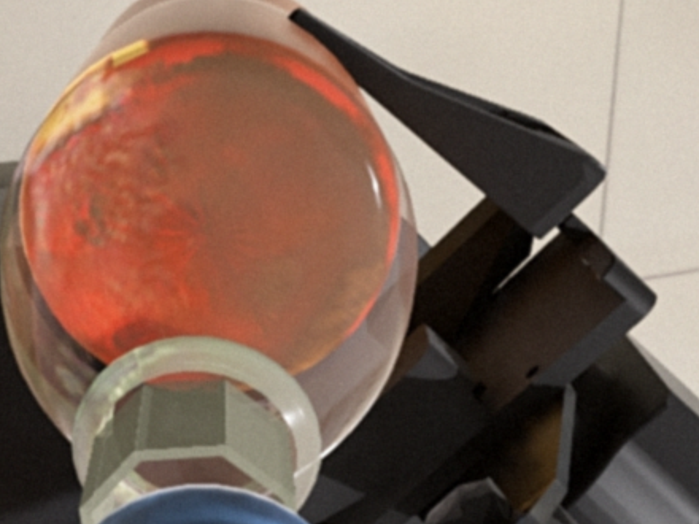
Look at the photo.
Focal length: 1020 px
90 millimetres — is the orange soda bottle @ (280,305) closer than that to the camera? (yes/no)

No

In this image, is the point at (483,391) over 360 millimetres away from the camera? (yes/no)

No

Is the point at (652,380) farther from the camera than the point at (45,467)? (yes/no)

No

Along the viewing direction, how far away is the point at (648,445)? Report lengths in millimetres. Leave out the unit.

250

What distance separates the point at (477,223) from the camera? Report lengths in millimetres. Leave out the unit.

284

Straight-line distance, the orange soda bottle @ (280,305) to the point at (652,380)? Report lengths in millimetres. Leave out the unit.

142

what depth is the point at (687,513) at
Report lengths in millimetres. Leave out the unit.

254

